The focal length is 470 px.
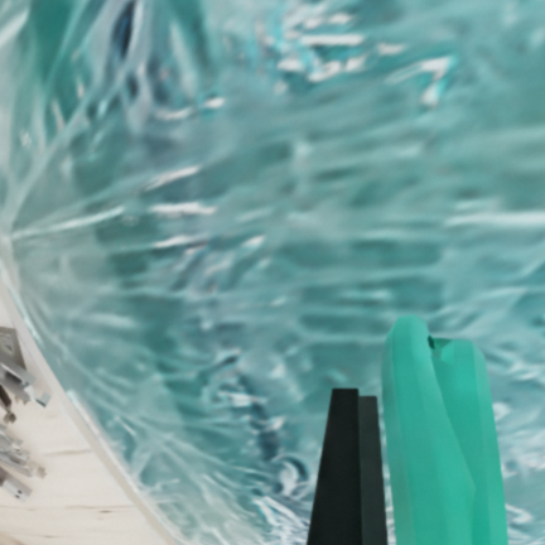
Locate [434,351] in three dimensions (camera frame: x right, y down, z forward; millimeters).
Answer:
(27, 13, 74)

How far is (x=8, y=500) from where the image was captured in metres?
0.220

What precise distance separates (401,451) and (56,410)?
0.185m

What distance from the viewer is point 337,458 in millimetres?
61

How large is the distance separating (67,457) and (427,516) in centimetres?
20.8

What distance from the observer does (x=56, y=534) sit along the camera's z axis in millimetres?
226

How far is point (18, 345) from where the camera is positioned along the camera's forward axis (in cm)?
16.5

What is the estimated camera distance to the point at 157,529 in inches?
8.12

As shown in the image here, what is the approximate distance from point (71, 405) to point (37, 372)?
0.021m

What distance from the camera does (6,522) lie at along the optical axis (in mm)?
233

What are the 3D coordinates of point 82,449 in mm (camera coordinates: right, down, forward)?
(-86, 75, 187)

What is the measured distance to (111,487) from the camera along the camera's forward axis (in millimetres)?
195

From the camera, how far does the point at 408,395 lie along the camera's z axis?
0.118ft

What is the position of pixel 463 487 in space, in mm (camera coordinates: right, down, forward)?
(13, 15, 28)

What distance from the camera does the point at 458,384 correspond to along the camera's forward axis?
4.0 centimetres
